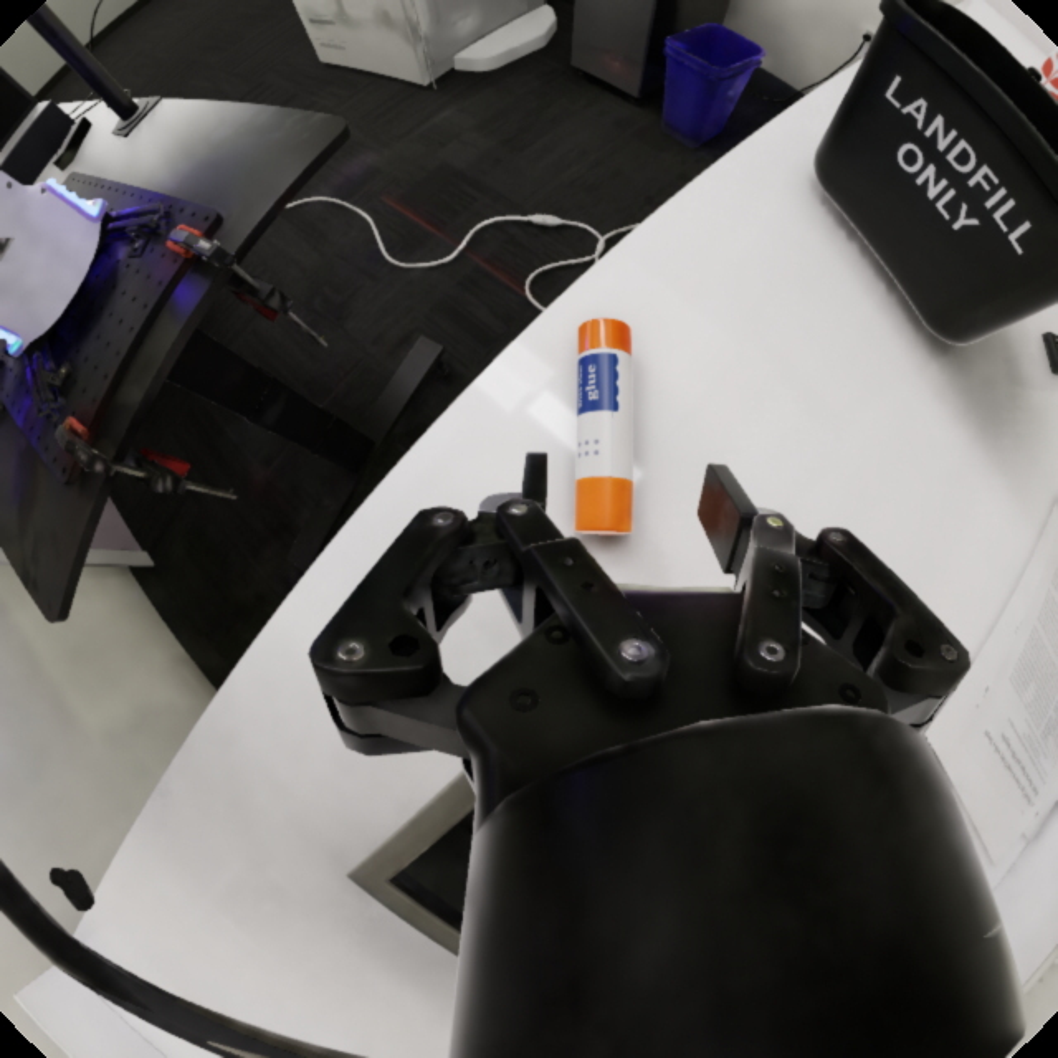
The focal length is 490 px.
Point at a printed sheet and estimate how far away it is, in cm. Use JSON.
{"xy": [986, 805], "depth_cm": 21.5}
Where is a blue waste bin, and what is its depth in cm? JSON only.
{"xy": [713, 83], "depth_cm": 84.3}
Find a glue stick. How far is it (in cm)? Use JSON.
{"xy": [604, 445], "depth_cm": 21.6}
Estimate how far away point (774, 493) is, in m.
0.239
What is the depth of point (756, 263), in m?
0.248
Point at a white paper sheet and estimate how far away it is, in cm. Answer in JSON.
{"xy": [1019, 757], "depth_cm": 21.6}
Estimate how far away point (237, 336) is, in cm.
117.2
